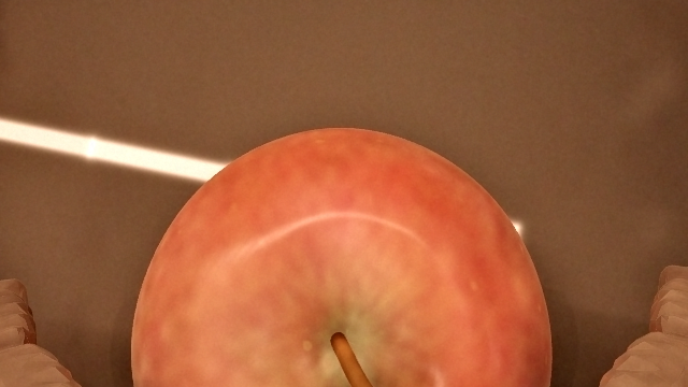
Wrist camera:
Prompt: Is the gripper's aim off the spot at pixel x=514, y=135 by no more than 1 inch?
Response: No

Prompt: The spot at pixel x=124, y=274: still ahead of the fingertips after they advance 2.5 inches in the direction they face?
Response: No

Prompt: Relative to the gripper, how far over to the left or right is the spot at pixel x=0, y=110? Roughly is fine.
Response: Left 4 inches

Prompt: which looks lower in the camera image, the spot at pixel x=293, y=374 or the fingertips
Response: The spot at pixel x=293, y=374

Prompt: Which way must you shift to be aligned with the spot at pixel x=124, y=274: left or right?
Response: Left

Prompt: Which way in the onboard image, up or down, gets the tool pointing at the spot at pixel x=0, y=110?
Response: Up

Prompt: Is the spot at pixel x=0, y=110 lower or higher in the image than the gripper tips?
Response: Higher

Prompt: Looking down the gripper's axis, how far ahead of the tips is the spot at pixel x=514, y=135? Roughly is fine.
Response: About 2 inches

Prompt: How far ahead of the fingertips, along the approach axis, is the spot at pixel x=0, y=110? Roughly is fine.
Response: About 2 inches

